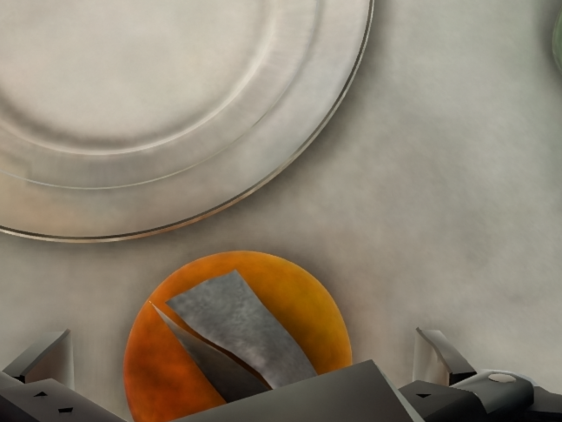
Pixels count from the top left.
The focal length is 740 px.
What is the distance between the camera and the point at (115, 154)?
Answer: 20.6 cm
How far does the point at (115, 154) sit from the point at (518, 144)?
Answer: 12.0 cm
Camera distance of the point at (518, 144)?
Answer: 22.8 cm
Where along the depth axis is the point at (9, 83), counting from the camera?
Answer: 22.1 cm
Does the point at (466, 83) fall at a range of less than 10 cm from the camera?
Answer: no
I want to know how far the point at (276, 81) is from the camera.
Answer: 21.0 cm
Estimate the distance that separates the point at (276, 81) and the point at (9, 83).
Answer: 8.0 cm
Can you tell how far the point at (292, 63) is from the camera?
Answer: 21.1 cm
